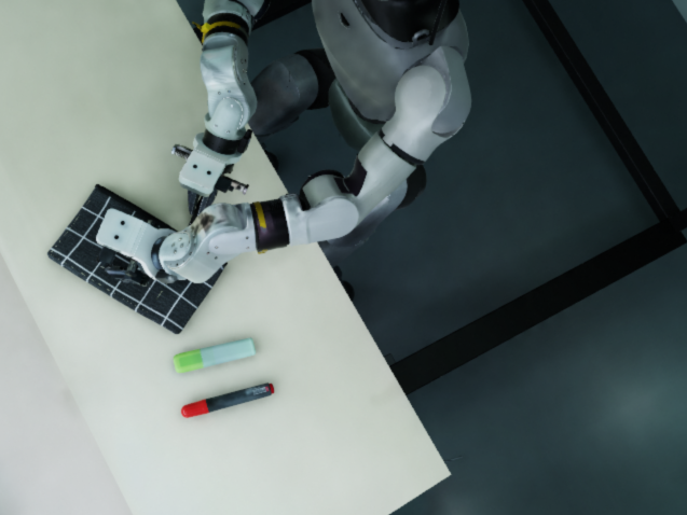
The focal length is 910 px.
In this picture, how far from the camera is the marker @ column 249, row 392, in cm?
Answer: 124
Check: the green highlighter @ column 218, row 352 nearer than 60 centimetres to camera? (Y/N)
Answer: N
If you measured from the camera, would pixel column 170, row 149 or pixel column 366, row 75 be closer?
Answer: pixel column 366, row 75
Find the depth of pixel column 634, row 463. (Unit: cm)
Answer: 212
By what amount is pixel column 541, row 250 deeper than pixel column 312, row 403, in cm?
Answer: 95
